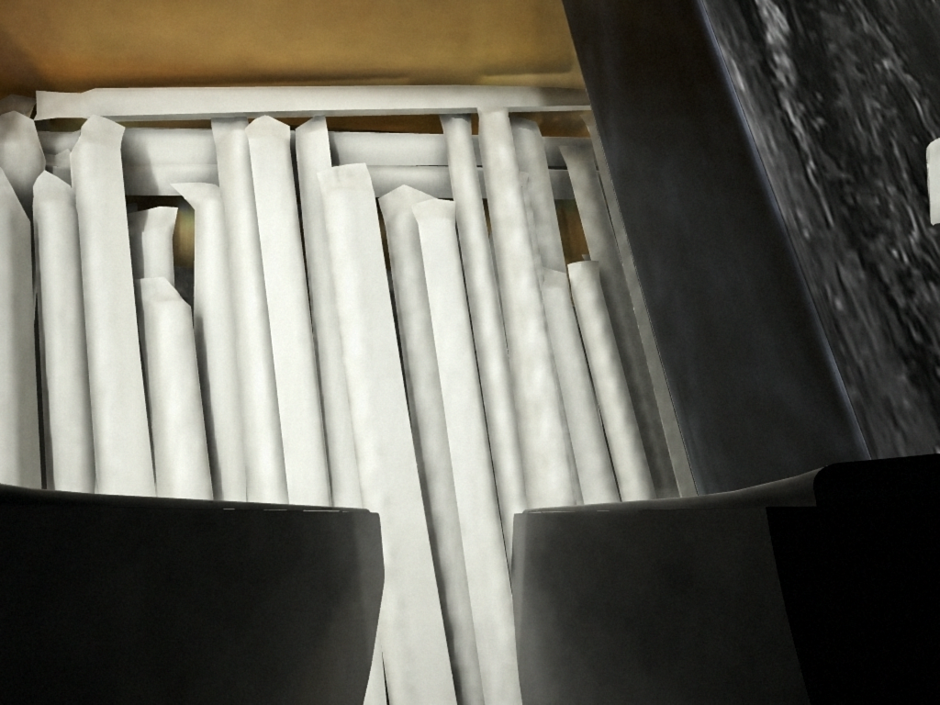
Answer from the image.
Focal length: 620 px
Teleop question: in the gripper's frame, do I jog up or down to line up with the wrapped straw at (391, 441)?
The gripper should go down.
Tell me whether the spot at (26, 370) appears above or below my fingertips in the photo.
In the photo, the spot at (26, 370) is above the fingertips.
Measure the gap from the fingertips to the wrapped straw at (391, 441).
Distance is 108 mm.
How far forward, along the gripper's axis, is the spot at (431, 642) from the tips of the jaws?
The spot at (431, 642) is 55 mm ahead.
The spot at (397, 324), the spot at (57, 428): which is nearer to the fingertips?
Pretty sure it's the spot at (57, 428).
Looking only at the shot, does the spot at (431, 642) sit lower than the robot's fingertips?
Yes.
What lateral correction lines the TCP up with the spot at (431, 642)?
Best guess: 8 mm to the left.
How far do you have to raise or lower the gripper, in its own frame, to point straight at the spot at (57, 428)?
The TCP, moving up or down in the end effector's frame to center on the spot at (57, 428), needs to go 36 mm down.
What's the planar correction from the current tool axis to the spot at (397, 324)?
It's 25 mm to the left and 40 mm down.
